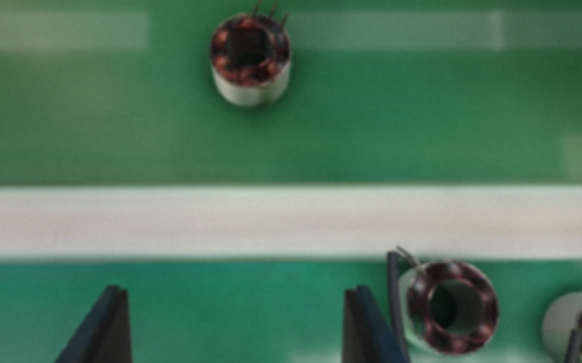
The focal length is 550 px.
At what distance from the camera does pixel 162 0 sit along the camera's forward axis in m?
0.336

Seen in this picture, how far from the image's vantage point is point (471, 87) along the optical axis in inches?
13.12

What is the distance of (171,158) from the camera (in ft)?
1.030

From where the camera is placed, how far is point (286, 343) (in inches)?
11.58

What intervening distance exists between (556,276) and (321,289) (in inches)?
5.05

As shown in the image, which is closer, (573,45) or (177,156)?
(177,156)

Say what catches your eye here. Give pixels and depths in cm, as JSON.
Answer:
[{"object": "motor stator", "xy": [275, 71], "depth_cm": 29.3}]

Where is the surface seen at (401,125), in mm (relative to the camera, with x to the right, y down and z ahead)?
(64, -33, 326)

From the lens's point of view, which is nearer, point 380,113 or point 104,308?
point 104,308

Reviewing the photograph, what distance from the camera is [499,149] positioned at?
1.067 feet

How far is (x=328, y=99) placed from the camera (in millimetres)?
327

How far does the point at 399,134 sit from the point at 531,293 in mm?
111

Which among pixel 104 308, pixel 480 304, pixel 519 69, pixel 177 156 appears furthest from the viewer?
pixel 519 69

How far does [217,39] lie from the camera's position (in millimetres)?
297

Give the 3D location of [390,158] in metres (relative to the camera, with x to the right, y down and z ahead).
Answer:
(0.057, -0.014, 0.321)

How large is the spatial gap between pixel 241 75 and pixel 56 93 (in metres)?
0.117

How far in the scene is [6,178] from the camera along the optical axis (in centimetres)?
30.6

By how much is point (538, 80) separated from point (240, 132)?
181 millimetres
